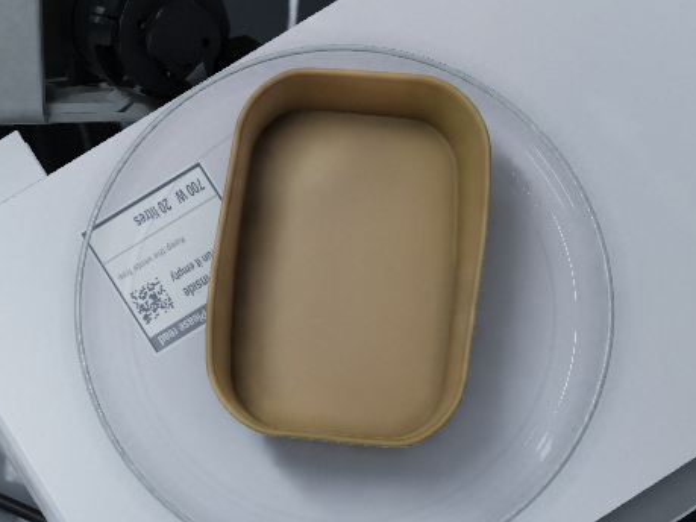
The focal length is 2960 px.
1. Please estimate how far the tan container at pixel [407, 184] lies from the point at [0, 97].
0.21 m.
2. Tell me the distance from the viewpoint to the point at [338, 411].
1.33 m.
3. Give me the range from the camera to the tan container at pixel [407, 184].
1.35 m.
